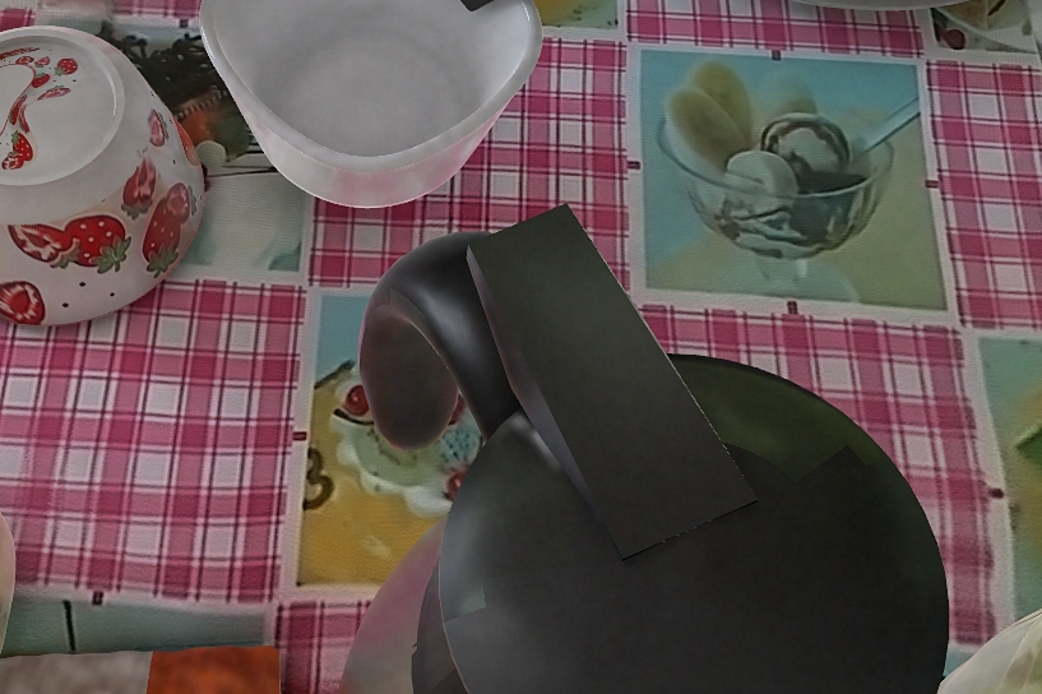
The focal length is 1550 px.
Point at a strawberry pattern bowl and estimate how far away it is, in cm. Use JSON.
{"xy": [102, 176], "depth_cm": 54.7}
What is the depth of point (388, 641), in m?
0.331
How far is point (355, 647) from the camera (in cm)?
36.5
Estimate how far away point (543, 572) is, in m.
0.259
